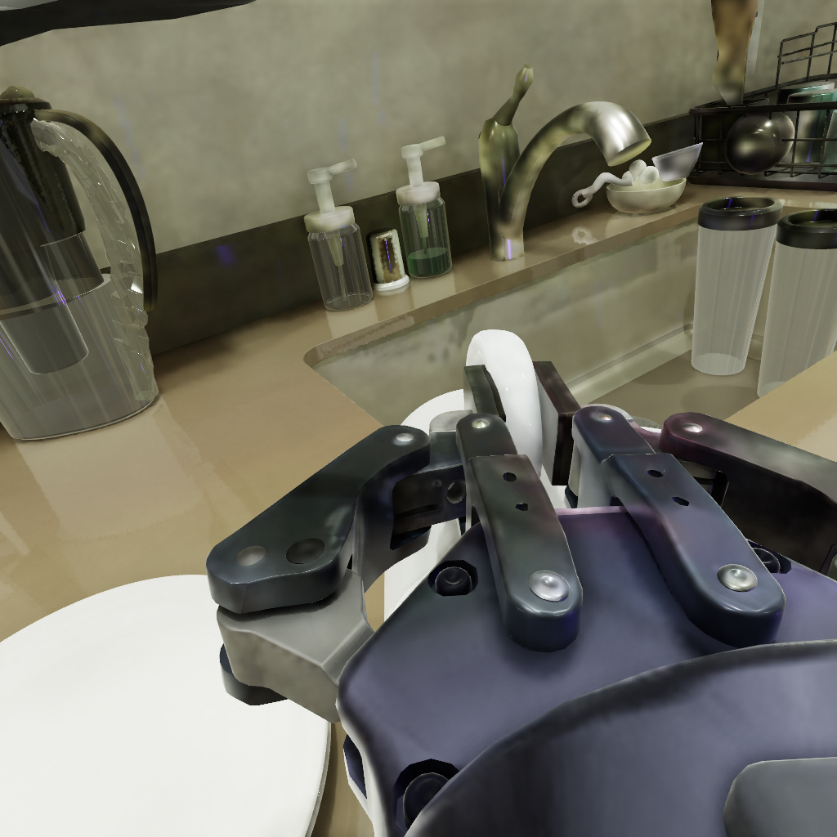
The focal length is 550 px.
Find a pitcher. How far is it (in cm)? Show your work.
Position in the image: (86, 313)
Edges: (79, 114), (79, 432)
Apparent size = 432 - 114 = 318 px
True size ≈ 26.7 cm
Depth = focal length · true size / apparent size = 550 · 26.7 / 318 = 46.2 cm
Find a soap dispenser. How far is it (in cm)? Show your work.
Position in the image: (333, 238)
Edges: (327, 167), (344, 309)
Apparent size = √((344 - 327)² + (309 - 167)²) = 143 px
True size ≈ 16.3 cm
Depth = focal length · true size / apparent size = 550 · 16.3 / 143 = 62.7 cm
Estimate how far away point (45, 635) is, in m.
0.276
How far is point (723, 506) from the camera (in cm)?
11.8
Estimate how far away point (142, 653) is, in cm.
26.7
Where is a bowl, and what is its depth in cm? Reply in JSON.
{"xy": [635, 185], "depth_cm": 93.3}
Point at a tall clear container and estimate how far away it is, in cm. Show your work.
Position in the image: (731, 294)
Edges: (712, 375), (742, 196)
Apparent size = √((742 - 712)² + (375 - 196)²) = 181 px
True size ≈ 25.5 cm
Depth = focal length · true size / apparent size = 550 · 25.5 / 181 = 77.5 cm
